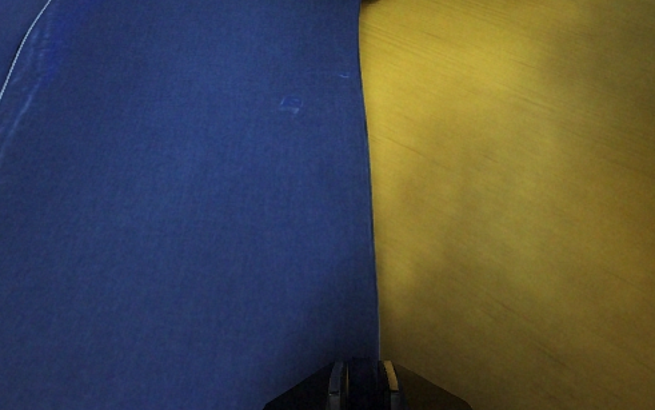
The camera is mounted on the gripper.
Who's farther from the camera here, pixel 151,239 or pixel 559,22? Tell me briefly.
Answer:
Measured from the camera, the farther of pixel 151,239 and pixel 559,22 is pixel 559,22.
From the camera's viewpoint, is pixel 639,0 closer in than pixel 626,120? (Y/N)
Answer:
N.
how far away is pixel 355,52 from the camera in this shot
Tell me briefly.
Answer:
Relative to the camera, pixel 355,52 sits at a depth of 0.224 m.
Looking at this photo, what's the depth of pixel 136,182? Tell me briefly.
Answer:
The distance between the lens and pixel 136,182 is 0.184 m.
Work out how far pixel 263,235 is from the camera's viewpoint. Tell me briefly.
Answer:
Pixel 263,235 is at a depth of 0.163 m.
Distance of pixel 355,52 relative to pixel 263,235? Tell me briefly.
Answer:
Measured in 3D, the distance from pixel 263,235 to pixel 355,52 is 0.141 m.
